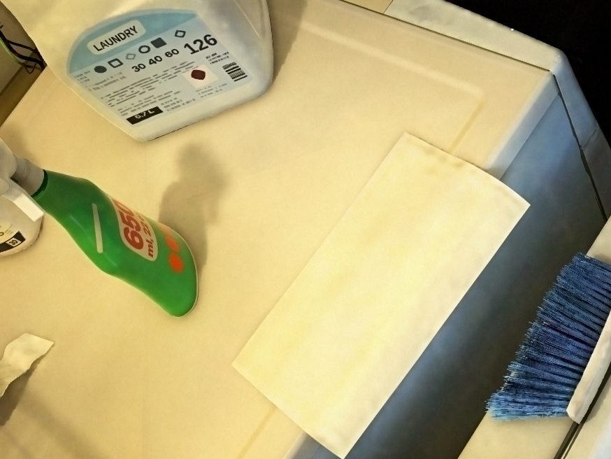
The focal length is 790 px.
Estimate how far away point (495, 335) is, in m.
0.92
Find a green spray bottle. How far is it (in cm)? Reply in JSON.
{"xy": [126, 248], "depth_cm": 74.1}
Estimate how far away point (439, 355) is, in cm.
83.6
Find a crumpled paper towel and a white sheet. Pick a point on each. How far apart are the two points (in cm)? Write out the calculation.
Crumpled paper towel: at (18, 355), depth: about 89.2 cm
White sheet: at (395, 294), depth: about 71.8 cm
Gap across the image: about 42.5 cm
Depth gap = 89.2 - 71.8 = 17.4 cm
Straight-line distance = sqrt(gap across the image^2 + depth gap^2) = sqrt(42.5^2 + 17.4^2) = 45.9 cm
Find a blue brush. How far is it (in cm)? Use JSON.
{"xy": [577, 387], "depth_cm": 66.6}
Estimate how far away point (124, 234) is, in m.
0.74
